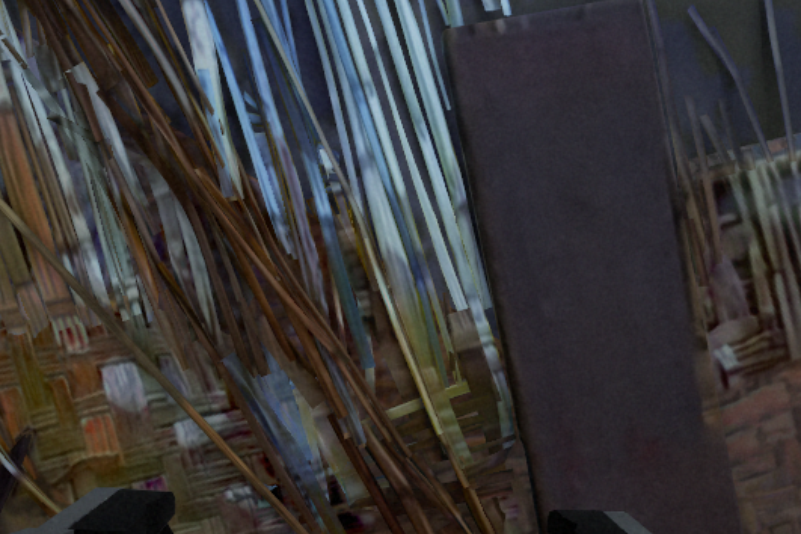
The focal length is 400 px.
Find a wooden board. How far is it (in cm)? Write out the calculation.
Location: (554, 242)
Edges: (498, 325), (696, 288)
Size in the image = √((696 − 498)² + (325 − 288)²) = 201 px
Real size ≈ 17.7 cm
Depth = focal length × real size ÷ size in the image = 400 × 17.7 ÷ 201 = 35.2 cm
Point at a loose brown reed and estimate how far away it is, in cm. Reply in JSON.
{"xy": [290, 300], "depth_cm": 31.4}
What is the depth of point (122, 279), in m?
0.356
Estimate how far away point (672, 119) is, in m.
0.356
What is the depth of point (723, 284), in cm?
37.2
